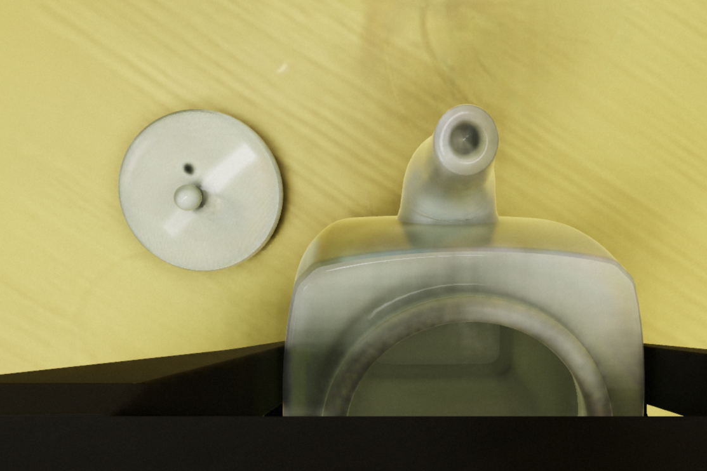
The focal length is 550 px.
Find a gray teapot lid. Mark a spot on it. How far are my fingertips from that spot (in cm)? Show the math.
Where the fingertips would meet: at (447, 368), depth ≈ 12.0 cm
Gray teapot lid: at (224, 184), depth ≈ 17.8 cm
Ahead = object depth - fingertip depth = 17.8 - 12.0 = 5.8 cm
Right of the fingertips ≈ -6.6 cm
Down from the fingertips ≈ -4.2 cm
Total distance = √(ahead² + right² + down²) = √(5.8² + (-6.6)² + (-4.2)²) = 9.7 cm
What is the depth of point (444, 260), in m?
0.09
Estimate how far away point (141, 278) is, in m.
0.20
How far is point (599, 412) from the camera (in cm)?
8.8
